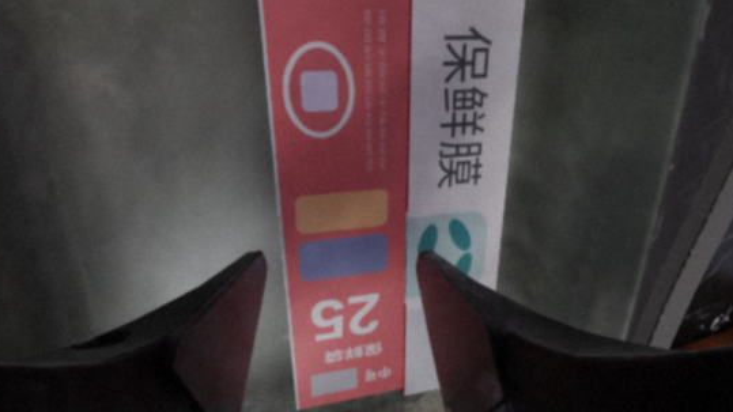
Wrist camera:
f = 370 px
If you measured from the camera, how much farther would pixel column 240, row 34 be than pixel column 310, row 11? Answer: around 2.9 centimetres
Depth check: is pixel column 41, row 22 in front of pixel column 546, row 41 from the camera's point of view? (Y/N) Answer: Y
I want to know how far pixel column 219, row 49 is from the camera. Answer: around 15.6 centimetres
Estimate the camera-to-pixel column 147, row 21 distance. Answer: around 14.6 centimetres
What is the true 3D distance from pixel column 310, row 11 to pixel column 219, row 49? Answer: around 5.2 centimetres
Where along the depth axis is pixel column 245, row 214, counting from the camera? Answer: around 18.0 centimetres
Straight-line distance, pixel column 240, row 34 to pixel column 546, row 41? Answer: around 14.5 centimetres
